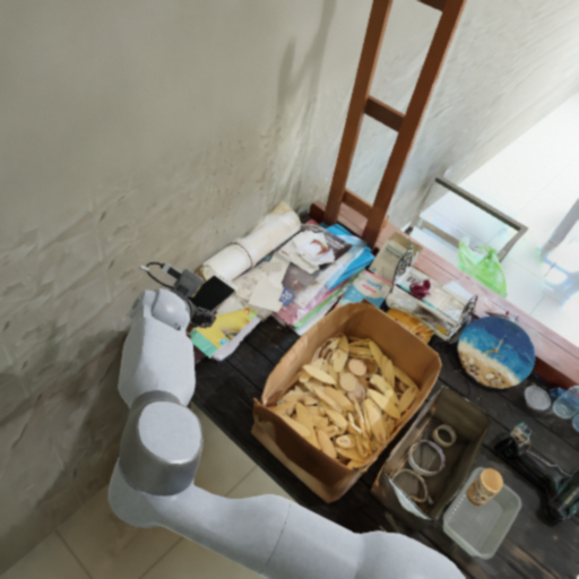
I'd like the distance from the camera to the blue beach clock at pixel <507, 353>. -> 1.39 meters.
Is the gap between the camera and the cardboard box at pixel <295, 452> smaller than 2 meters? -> Yes.
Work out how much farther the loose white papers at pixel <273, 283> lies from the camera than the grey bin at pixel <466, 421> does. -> 0.22 meters.
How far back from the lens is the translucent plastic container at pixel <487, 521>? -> 1.14 meters.
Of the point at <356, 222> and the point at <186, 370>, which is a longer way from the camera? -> The point at <356, 222>.
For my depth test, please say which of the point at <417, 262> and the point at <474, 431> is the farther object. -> The point at <417, 262>.
